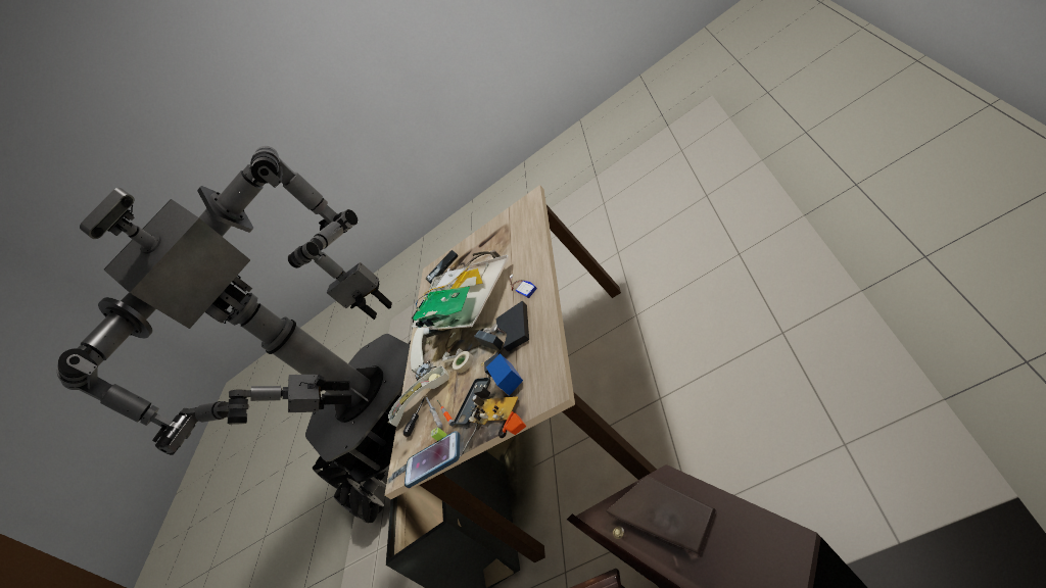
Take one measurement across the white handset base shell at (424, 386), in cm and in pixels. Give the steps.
Actual span ≈ 21.3 cm
Edge pixels: (389, 419), (445, 368)
Apparent span = √((445 - 389)² + (419 - 368)²) = 76 px
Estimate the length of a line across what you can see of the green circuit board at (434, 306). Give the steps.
Actual span ≈ 18.6 cm
Edge pixels: (412, 319), (469, 288)
Apparent span = √((469 - 412)² + (319 - 288)²) = 65 px
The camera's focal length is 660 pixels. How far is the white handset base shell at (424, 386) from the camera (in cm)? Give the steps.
Depth = focal length × actual span / apparent span = 660 × 21.3 / 76 = 185.0 cm
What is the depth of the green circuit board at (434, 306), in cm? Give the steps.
Depth = focal length × actual span / apparent span = 660 × 18.6 / 65 = 188.9 cm
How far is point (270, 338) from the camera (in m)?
2.297
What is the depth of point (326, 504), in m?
2.823
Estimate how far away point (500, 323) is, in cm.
177.6
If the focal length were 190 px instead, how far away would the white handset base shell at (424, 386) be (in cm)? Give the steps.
Depth = focal length × actual span / apparent span = 190 × 21.3 / 76 = 53.2 cm
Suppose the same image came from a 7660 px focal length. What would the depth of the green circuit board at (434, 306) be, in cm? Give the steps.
Depth = focal length × actual span / apparent span = 7660 × 18.6 / 65 = 2191.9 cm
